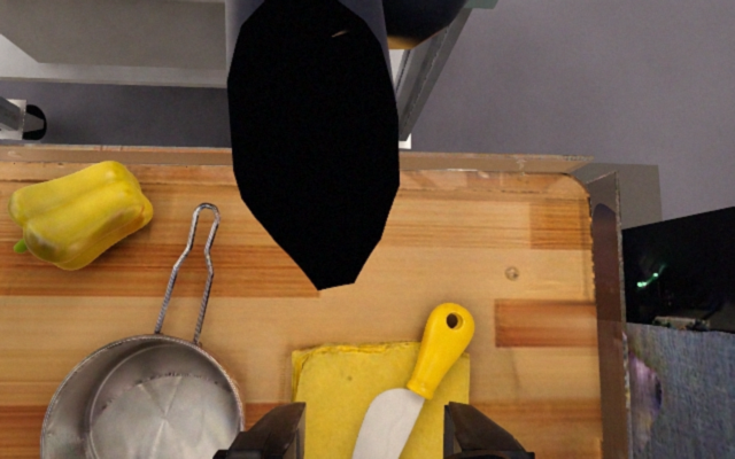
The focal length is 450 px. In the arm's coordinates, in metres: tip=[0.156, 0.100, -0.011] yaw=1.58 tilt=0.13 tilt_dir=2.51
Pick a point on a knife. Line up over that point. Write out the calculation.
Knife: at (394, 410)
Spot straight below the gripper: (360, 381)
Error right in the image ≈ 0.019 m
Error up in the image ≈ -0.015 m
Image right, in the arm's axes = (cos(yaw), sin(yaw)) = (cos(1.58), sin(1.58)) = (-0.009, 1.000)
Image up, in the arm's axes = (-sin(yaw), cos(yaw)) = (-1.000, -0.009)
Move = error right × image right + error up × image up = 0.019 × (-0.009, 1.000) + (-0.015) × (-1.000, -0.009) = (0.015, 0.019) m
Goal = tip + move = (0.156, 0.100) + (0.015, 0.019) = (0.171, 0.119) m
Length of the move = √(0.015² + 0.019²) = 0.024 m
Lined up before the move (within 0.02 m)? 0.024 ≥ 0.02, so no
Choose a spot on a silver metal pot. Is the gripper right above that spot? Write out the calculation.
Silver metal pot: at (194, 412)
Spot straight below the gripper: (360, 381)
Error right in the image ≈ -0.095 m
Error up in the image ≈ -0.018 m
Image right, in the arm's axes = (cos(yaw), sin(yaw)) = (cos(1.58), sin(1.58)) = (-0.009, 1.000)
Image up, in the arm's axes = (-sin(yaw), cos(yaw)) = (-1.000, -0.009)
Move = error right × image right + error up × image up = -0.095 × (-0.009, 1.000) + (-0.018) × (-1.000, -0.009) = (0.019, -0.095) m
Goal = tip + move = (0.156, 0.100) + (0.019, -0.095) = (0.175, 0.005) m
Length of the move = √(0.019² + (-0.095)²) = 0.097 m
Lined up (within 0.02 m)? 0.097 ≥ 0.02, so no
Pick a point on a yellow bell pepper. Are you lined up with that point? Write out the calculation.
Yellow bell pepper: at (61, 205)
Spot straight below the gripper: (360, 381)
Error right in the image ≈ -0.155 m
Error up in the image ≈ 0.094 m
Image right, in the arm's axes = (cos(yaw), sin(yaw)) = (cos(1.58), sin(1.58)) = (-0.009, 1.000)
Image up, in the arm's axes = (-sin(yaw), cos(yaw)) = (-1.000, -0.009)
Move = error right × image right + error up × image up = -0.155 × (-0.009, 1.000) + 0.094 × (-1.000, -0.009) = (-0.093, -0.156) m
Goal = tip + move = (0.156, 0.100) + (-0.093, -0.156) = (0.063, -0.056) m
Length of the move = √((-0.093)² + (-0.156)²) = 0.182 m
Lined up (within 0.02 m)? 0.182 ≥ 0.02, so no
